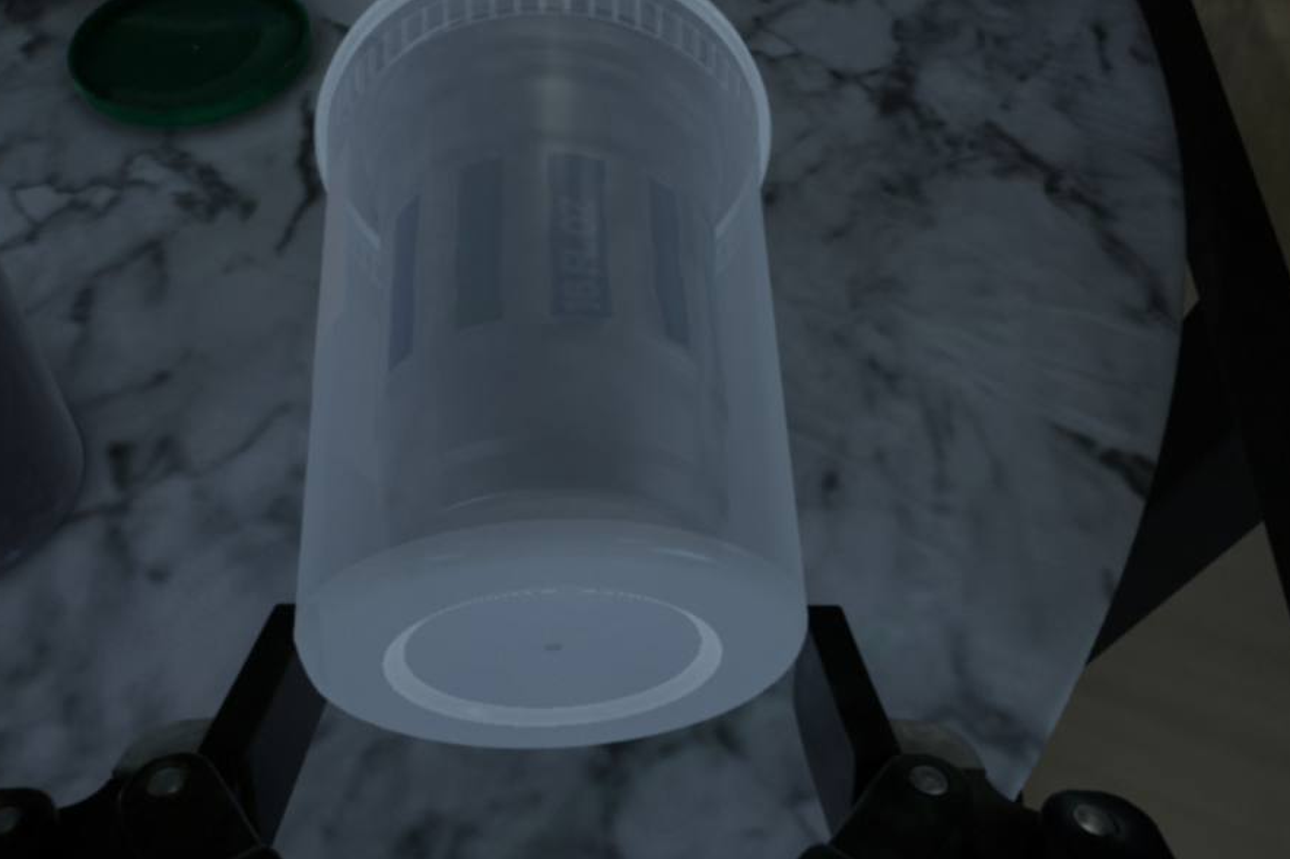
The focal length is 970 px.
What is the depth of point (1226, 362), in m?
0.355
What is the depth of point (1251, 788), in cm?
91.3
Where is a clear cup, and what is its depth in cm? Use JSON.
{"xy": [498, 578], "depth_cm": 13.8}
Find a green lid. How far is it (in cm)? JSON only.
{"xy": [167, 61], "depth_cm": 36.0}
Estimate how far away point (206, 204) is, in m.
0.319
